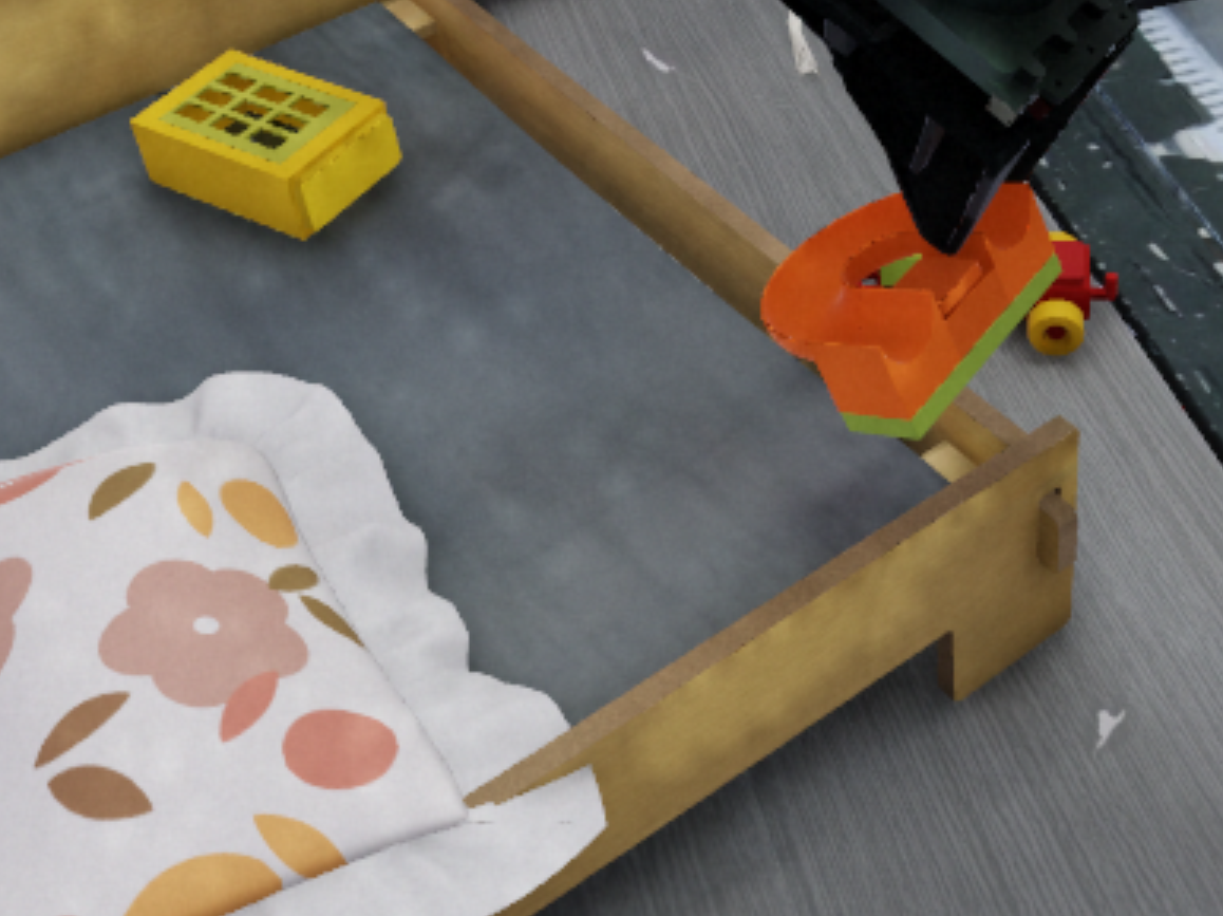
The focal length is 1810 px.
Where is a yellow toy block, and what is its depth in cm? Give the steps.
Position in the image: (340, 141)
Edge pixels: (158, 99), (376, 183)
Apparent size = √((376 − 158)² + (183 − 99)²) = 234 px
Physical size ≈ 10.7 cm
Depth = focal length × physical size ÷ apparent size = 1810 × 10.7 ÷ 234 = 82.8 cm
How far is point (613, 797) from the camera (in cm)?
57.7
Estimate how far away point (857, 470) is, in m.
0.680
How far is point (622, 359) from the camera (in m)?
0.740
